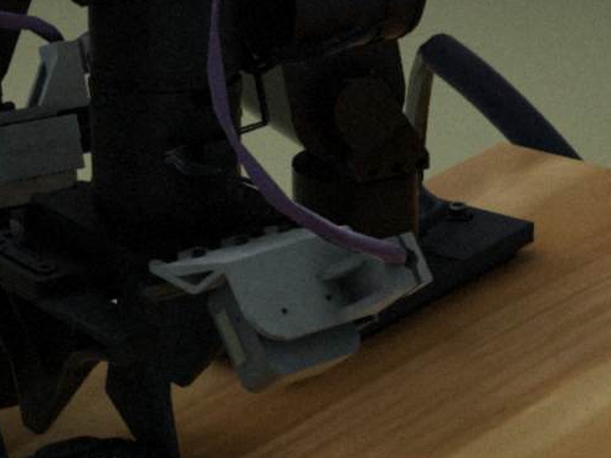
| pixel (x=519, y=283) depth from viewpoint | 1.62 m |
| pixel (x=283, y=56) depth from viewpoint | 1.20 m |
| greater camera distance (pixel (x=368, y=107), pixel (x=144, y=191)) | Pixel (x=368, y=107) |
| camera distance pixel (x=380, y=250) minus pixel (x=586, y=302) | -0.47 m |
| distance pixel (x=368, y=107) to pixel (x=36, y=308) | 0.32 m |
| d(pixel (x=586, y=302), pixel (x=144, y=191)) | 0.45 m |
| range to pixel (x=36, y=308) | 1.24 m |
